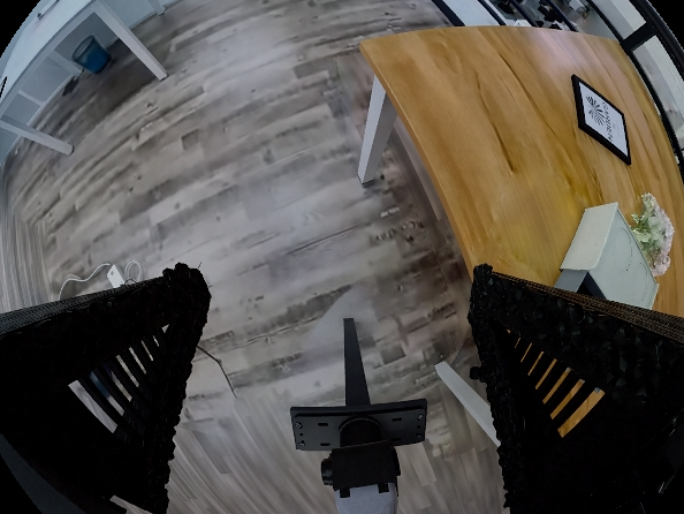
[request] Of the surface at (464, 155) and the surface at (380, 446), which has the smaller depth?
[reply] The surface at (380, 446)
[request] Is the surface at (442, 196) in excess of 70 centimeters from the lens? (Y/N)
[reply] N
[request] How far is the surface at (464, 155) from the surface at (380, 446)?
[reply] Approx. 41.1 centimeters
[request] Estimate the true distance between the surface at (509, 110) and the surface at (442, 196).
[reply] Approx. 22.4 centimeters
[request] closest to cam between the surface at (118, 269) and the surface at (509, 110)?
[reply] The surface at (509, 110)
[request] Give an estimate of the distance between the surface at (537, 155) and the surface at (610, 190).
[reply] Approx. 23.5 centimeters
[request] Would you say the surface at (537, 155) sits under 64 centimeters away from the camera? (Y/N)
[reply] Y
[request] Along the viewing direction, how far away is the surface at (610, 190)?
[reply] Approx. 36.8 centimeters
